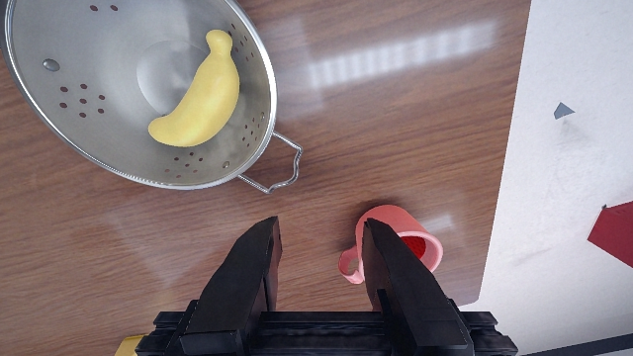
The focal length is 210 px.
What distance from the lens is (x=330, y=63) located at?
0.12 metres

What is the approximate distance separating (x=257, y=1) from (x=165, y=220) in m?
0.17

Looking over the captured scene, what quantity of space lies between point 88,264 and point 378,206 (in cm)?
26.7

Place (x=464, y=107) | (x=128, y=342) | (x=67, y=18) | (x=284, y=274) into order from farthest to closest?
(x=128, y=342) → (x=284, y=274) → (x=464, y=107) → (x=67, y=18)

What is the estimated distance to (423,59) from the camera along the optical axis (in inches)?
4.88

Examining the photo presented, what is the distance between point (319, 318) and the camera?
0.198 feet

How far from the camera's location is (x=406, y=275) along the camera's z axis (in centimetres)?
6.3

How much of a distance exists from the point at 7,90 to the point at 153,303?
0.21 meters

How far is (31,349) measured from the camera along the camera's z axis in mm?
248

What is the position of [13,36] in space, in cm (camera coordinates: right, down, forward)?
(-11.5, -5.4, 7.8)

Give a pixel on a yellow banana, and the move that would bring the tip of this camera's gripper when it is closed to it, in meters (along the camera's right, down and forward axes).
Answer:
[191, 124], offset (-0.067, -0.056, 0.008)

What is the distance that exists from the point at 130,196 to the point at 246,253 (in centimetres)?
14.6

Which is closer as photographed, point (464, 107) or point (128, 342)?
point (464, 107)

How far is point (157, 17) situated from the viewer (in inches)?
3.86

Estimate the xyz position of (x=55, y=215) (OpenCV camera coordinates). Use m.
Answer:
(-0.203, 0.029, 0.160)

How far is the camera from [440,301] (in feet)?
0.18

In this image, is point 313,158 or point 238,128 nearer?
point 238,128

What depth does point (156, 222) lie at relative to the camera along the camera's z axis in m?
0.17
